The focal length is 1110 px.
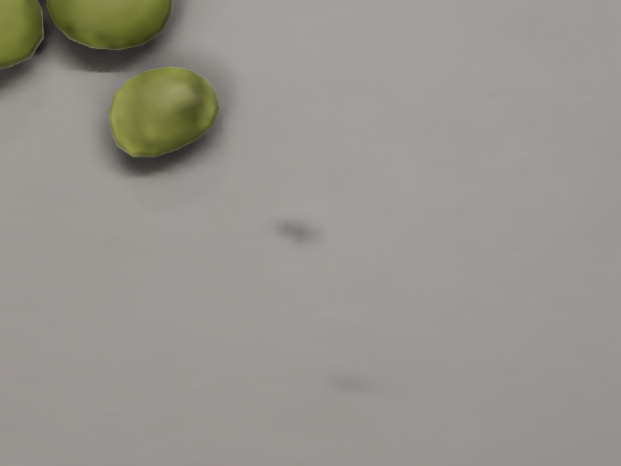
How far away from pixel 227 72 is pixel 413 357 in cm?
6.1

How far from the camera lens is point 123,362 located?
0.196m

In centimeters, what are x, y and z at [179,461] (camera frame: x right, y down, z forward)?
(-2.3, 4.0, 19.5)

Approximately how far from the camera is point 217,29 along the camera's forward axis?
199 millimetres

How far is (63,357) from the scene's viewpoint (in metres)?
0.196

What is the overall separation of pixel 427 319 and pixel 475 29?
5.3cm

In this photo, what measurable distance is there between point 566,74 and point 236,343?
0.250 feet

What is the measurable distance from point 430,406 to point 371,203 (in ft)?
0.122

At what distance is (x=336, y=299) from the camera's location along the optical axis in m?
0.197

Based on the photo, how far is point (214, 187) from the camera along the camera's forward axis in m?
0.197

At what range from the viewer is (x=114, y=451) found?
0.639 feet

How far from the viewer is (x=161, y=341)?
0.196 meters

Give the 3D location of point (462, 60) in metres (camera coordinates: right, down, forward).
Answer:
(0.027, -0.031, 0.199)

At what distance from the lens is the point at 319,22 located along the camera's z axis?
199mm
